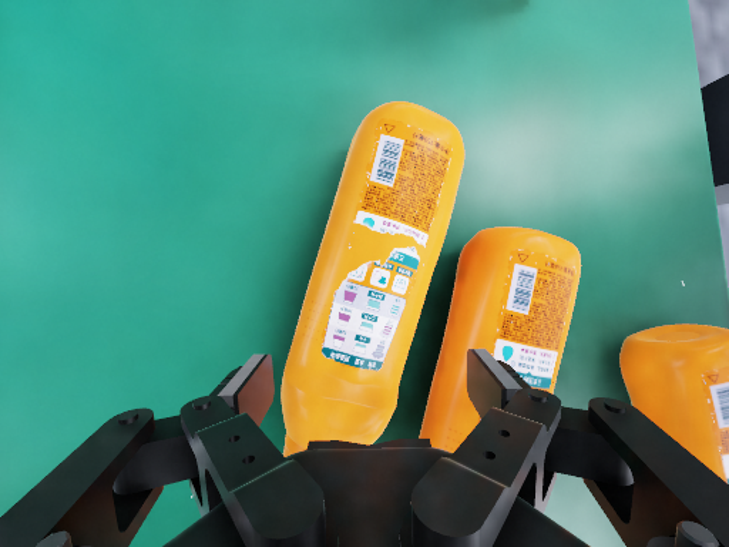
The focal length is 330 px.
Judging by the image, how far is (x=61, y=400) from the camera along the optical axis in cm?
23.5

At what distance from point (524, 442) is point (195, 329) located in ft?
0.808

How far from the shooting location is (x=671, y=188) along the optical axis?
34.2 cm

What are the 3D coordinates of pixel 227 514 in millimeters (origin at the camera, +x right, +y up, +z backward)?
(-26, -46, -62)

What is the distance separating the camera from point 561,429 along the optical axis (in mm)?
91

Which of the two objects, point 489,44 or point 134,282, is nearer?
point 134,282

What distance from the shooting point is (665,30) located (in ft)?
1.165

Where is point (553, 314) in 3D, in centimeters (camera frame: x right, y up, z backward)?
(13.3, -2.9, -23.1)

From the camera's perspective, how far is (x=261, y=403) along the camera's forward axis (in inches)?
5.07

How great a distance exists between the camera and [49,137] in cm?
24.5

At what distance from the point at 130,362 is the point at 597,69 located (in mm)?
506

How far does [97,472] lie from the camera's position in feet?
0.240

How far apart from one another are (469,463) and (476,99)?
0.329 meters

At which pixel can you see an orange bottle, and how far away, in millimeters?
(336, 332), 210 millimeters

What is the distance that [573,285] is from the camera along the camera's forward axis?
0.783 feet

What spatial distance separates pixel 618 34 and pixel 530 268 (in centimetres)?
31.3

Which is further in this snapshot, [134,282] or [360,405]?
[134,282]

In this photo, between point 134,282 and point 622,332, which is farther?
point 622,332
